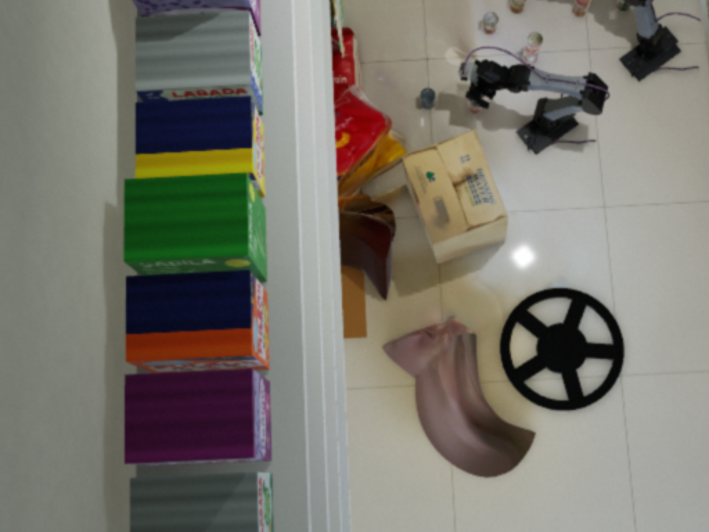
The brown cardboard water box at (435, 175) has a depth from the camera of 3.38 m.
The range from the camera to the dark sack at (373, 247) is 3.48 m.
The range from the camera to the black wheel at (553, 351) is 3.59 m.
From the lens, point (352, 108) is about 3.60 m away.
